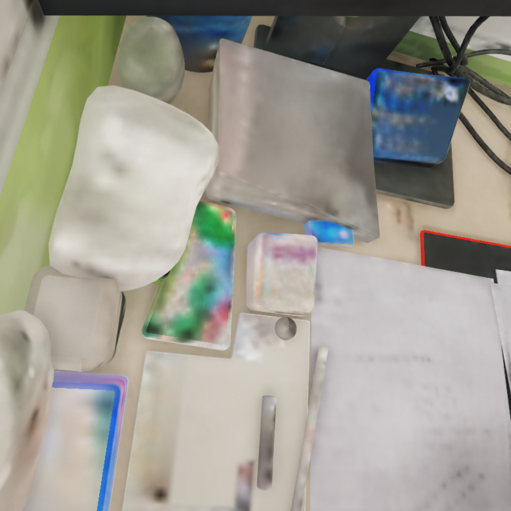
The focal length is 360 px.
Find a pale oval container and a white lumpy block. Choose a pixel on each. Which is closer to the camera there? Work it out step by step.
Pale oval container: at (144, 60), depth ≈ 28.0 cm
White lumpy block: at (133, 182), depth ≈ 21.8 cm
Depths: 21.8 < 28.0
Answer: white lumpy block
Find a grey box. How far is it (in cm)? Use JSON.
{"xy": [291, 106], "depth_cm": 31.9}
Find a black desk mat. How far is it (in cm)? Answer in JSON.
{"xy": [434, 249], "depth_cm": 37.5}
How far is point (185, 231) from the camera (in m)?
0.244
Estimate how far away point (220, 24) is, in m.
0.312
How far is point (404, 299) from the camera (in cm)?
35.3
